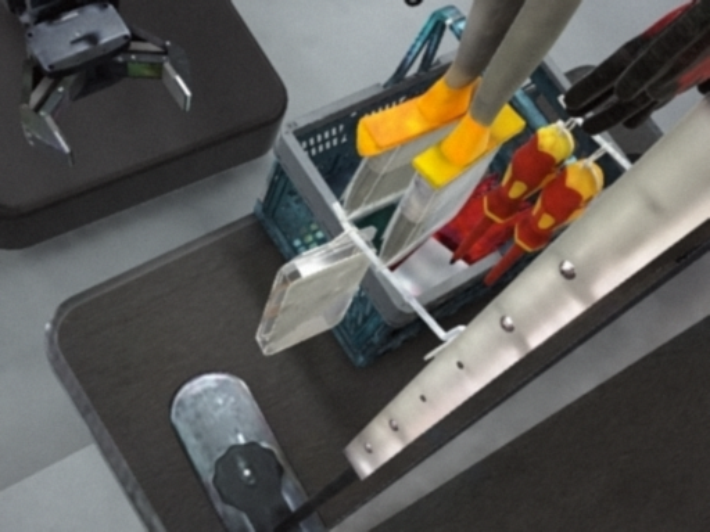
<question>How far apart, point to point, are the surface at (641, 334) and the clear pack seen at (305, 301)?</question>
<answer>~12.8 inches</answer>
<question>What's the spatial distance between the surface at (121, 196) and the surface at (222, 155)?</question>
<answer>~7.6 inches</answer>
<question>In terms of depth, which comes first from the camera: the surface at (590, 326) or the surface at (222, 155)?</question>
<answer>the surface at (590, 326)</answer>
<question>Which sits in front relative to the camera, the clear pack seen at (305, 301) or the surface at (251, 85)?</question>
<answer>the clear pack seen at (305, 301)</answer>
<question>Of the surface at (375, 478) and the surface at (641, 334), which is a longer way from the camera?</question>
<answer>the surface at (375, 478)</answer>
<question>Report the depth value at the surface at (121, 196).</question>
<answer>~60.5 inches</answer>
